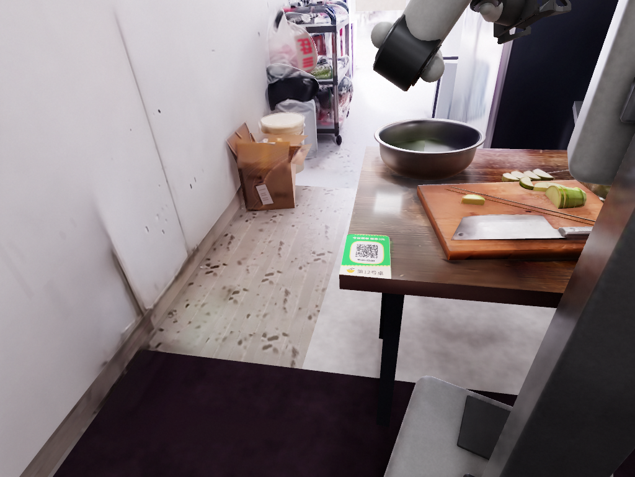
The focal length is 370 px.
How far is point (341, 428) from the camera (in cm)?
113.5
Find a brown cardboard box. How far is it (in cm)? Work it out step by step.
Location: (275, 156)
Edge pixels: (252, 211), (271, 133)
Size in the image = √((271 - 252)² + (211 - 133)²) = 80 px
Actual size ≈ 50.3 cm
Distance = focal length × actual size / size in the image = 370 × 50.3 / 80 = 232.6 cm
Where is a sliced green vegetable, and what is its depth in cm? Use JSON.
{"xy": [556, 195], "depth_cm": 72.1}
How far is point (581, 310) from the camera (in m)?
0.360
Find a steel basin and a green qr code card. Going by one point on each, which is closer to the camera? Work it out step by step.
Steel basin: pixel (450, 152), depth ≈ 81.1 cm
Green qr code card: pixel (364, 253), depth ≈ 65.7 cm
Depths: 65.7 < 81.1
Closer to the camera: green qr code card
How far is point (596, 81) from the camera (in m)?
0.387
